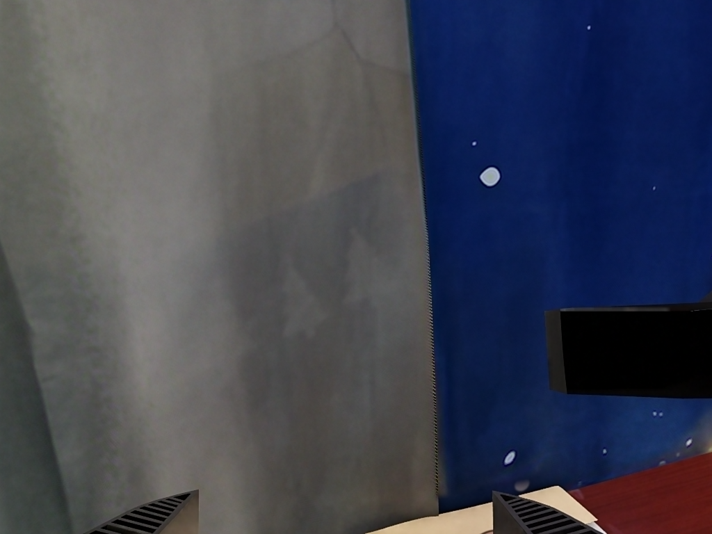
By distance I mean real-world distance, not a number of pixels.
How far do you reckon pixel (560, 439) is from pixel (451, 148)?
Around 31.2 cm
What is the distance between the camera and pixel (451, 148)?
Around 40.6 cm
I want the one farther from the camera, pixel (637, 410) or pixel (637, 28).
Pixel (637, 410)
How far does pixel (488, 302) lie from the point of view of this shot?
Around 44.4 cm
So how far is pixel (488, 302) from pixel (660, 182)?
Around 20.6 cm
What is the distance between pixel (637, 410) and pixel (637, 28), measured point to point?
Around 37.4 cm
